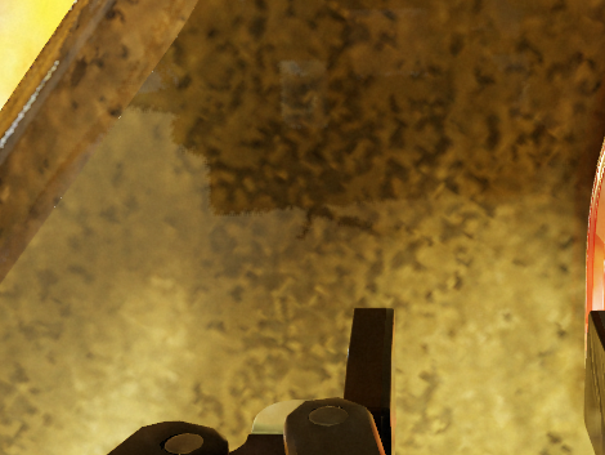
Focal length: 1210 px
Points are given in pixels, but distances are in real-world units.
The straight-line distance between the spot at pixel (277, 450) and the spot at pixel (376, 321) is 3.7 centimeters.
Out of the spot at pixel (368, 442) and the spot at pixel (376, 321), the one further from the camera is the spot at pixel (376, 321).
The direct distance between the spot at pixel (339, 405) and the spot at pixel (368, 442) works out to 1.1 centimeters.
Relative to the camera, the spot at pixel (366, 409) sits at a depth of 16.2 centimeters.
From the viewpoint of this photo, the spot at pixel (277, 450) is 16.4 centimeters away.
